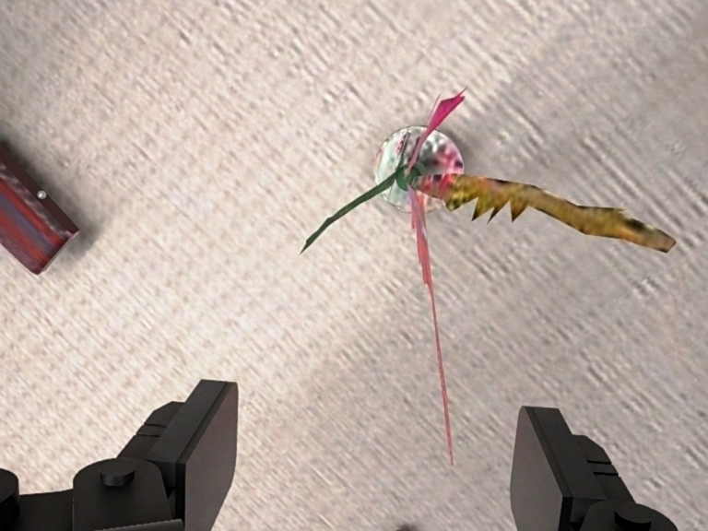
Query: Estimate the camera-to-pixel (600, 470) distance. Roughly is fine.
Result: Pixel (600, 470) sits about 5 in away.
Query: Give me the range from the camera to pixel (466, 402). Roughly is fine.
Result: It's about 14 in away.
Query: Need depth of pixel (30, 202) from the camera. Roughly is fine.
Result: It's about 14 in away.
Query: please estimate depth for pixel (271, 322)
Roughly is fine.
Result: 15 in from the camera.
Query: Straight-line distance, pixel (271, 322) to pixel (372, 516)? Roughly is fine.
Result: Close to 4 in.
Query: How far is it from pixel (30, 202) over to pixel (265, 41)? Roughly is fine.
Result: approx 5 in
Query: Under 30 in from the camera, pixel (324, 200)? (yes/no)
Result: Yes.
